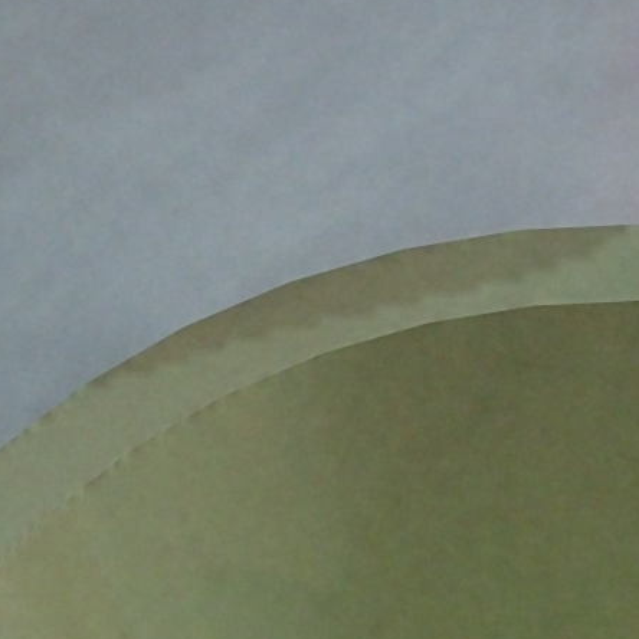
From the camera, how far is pixel (117, 472)?
Answer:
79.7 cm
Is it more than 100 cm from the camera to pixel (402, 622)? (yes/no)
Answer:
no
What depth does the camera see pixel (384, 446) at?
Answer:
82.5 cm
What's the distance from my viewpoint to pixel (157, 428)?
Answer:
79.7 cm
How far does the camera sit from pixel (366, 596)?
Answer:
85.5 cm
